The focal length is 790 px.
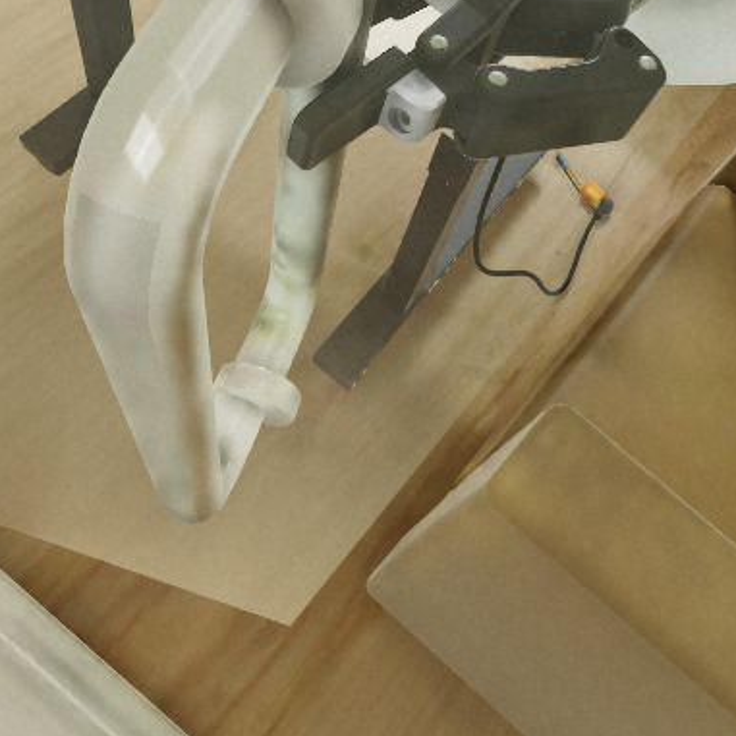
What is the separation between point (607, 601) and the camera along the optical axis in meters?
0.57

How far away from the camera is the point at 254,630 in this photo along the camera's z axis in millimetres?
1199

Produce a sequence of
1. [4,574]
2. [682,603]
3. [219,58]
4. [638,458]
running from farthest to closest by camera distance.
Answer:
[4,574], [638,458], [682,603], [219,58]

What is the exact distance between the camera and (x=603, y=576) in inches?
22.30

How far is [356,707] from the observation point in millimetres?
1179

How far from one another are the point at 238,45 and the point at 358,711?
1190 millimetres

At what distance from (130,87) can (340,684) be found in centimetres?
118.4

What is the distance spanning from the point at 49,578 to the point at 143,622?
0.484ft

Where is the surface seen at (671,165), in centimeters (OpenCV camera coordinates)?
(65.8, -44.0, 165.3)

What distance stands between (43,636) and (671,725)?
83.8 cm

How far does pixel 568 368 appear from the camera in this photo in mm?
892

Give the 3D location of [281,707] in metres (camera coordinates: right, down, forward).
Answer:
(-0.120, 0.484, 1.167)

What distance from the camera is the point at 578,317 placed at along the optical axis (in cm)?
147.7

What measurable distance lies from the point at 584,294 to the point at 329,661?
31.59 inches

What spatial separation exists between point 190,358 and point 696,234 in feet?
3.17

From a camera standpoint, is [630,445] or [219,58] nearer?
[219,58]

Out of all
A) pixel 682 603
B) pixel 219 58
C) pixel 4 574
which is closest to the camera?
pixel 219 58

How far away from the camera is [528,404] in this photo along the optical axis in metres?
0.88

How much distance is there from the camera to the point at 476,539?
0.66m

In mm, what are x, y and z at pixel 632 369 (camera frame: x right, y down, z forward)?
(306, 2, 893)

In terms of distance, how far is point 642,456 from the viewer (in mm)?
854

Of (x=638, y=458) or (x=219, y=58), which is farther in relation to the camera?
(x=638, y=458)

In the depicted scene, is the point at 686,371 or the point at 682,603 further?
the point at 686,371
